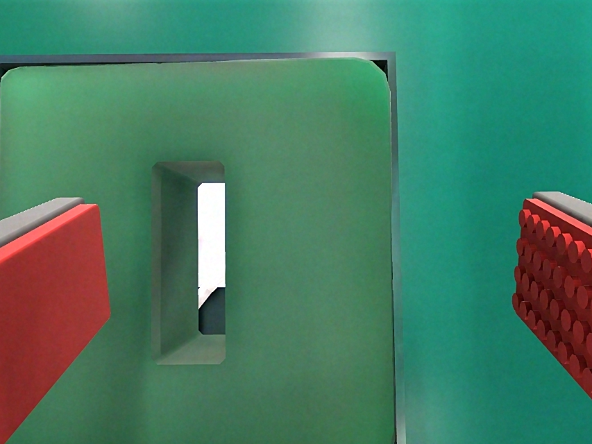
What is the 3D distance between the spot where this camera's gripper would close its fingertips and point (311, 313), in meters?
0.038

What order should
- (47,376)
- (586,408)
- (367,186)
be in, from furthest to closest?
1. (586,408)
2. (367,186)
3. (47,376)

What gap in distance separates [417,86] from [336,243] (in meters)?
0.105

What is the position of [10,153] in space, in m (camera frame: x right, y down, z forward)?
(-0.074, -0.018, 0.150)

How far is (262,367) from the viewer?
0.467 feet

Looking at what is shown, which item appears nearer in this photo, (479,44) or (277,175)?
(277,175)

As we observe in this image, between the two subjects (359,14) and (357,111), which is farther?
(359,14)

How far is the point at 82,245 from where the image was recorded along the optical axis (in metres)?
0.092

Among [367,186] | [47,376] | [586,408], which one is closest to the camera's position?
[47,376]

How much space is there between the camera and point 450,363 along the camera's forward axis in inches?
8.31

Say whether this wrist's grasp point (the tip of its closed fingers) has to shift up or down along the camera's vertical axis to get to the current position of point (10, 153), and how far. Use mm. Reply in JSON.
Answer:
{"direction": "up", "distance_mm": 22}

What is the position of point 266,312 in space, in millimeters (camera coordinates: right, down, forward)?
(-8, 23, 143)

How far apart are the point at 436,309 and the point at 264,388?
9.4 centimetres

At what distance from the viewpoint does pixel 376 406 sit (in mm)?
140

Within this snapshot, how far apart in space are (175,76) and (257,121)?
0.081 ft

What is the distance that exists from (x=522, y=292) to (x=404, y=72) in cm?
14.3

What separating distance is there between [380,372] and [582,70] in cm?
15.7

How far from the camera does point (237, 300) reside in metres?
0.144

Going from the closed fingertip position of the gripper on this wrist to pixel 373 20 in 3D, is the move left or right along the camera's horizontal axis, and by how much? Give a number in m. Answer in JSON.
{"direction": "right", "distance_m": 0.028}

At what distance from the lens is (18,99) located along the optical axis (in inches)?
5.91

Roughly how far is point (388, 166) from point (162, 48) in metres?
0.125

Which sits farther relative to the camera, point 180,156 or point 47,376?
point 180,156

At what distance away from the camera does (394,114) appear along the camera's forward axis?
145 mm

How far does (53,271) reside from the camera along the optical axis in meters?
0.082

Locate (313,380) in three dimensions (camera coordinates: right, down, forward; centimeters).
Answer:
(0.4, 4.0, 14.1)

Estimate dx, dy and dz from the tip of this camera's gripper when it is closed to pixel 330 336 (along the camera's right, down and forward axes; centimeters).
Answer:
(0.6, 2.4, 3.3)

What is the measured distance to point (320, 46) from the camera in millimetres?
224
